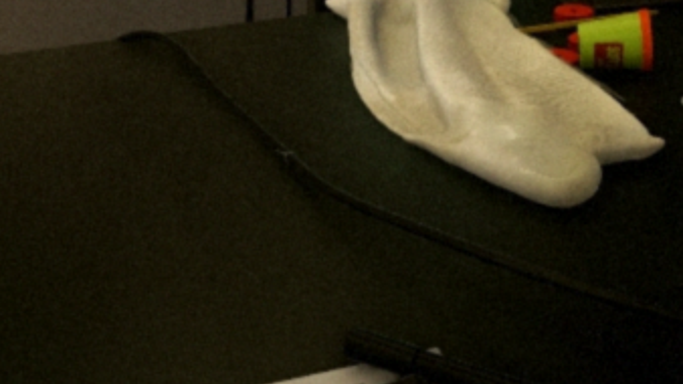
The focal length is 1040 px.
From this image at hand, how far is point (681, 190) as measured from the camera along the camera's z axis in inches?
27.58

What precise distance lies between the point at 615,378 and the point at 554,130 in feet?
0.760

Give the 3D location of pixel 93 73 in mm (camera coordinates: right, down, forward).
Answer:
(-217, -103, 902)

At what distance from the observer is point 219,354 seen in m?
0.551

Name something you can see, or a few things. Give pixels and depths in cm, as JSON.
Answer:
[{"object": "lime-green tapered container", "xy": [617, 51], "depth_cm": 85.9}, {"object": "cream cloth", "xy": [435, 29], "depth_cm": 85.0}]

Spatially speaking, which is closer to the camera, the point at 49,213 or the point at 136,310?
the point at 136,310

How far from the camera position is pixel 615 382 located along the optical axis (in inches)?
20.74

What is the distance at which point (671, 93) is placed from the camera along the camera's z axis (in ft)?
2.750

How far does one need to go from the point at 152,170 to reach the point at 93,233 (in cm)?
8.9

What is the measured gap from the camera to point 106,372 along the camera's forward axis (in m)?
0.539

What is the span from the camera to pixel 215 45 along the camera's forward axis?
956 mm

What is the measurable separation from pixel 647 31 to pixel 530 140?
21.5 centimetres

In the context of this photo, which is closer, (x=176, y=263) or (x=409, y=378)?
(x=409, y=378)

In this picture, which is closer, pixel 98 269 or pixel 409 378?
pixel 409 378

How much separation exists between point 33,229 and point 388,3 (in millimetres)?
442

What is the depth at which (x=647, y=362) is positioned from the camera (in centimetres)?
54.2

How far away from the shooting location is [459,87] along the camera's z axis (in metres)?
0.773

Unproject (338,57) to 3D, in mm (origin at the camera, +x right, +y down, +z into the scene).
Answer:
(-3, -118, 922)
